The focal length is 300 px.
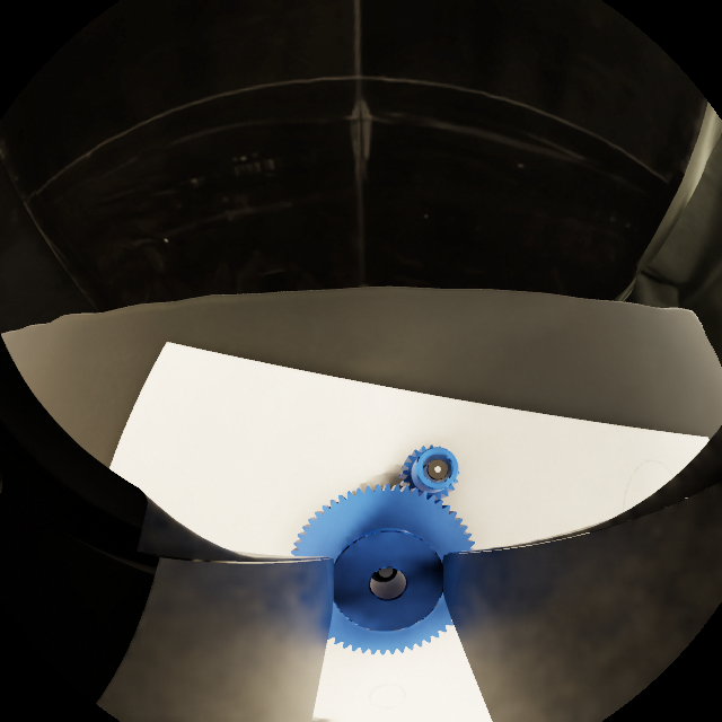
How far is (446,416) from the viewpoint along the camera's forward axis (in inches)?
5.03

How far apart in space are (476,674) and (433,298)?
0.171 meters

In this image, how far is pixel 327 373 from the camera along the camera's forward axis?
0.482ft

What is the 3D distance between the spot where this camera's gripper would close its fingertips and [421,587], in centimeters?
1.2

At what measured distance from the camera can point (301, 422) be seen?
127mm

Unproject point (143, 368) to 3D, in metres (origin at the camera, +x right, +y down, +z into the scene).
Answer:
(-0.131, 0.004, 0.148)

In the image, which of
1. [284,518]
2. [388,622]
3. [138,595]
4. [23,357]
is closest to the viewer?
[138,595]

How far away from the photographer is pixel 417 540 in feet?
0.243

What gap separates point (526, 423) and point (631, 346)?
0.125 metres

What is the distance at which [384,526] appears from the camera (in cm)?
8.5

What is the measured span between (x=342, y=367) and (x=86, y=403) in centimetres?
17.3

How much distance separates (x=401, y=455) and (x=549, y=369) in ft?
0.328

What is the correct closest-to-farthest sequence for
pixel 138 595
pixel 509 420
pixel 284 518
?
pixel 138 595 < pixel 284 518 < pixel 509 420

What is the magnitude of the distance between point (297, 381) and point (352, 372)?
0.091 feet

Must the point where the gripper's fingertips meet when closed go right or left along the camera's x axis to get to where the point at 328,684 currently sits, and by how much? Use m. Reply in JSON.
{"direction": "left", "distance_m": 0.020}

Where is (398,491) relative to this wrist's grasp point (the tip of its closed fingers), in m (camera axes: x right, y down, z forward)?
(0.005, -0.019, 0.018)

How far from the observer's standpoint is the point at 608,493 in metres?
0.102

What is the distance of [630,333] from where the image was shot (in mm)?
157

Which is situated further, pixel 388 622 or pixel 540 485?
pixel 540 485

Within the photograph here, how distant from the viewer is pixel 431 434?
0.406 feet

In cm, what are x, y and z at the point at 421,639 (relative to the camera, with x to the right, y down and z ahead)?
(2.0, 9.1, 6.6)

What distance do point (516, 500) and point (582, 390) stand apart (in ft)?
0.268

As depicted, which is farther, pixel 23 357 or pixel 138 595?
pixel 23 357

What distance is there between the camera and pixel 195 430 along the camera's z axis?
0.124 meters

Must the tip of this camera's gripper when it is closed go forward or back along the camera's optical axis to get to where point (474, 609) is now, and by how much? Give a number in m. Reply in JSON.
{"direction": "back", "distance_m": 0.027}

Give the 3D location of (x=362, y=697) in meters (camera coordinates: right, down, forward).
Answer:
(0.001, 0.133, 0.063)
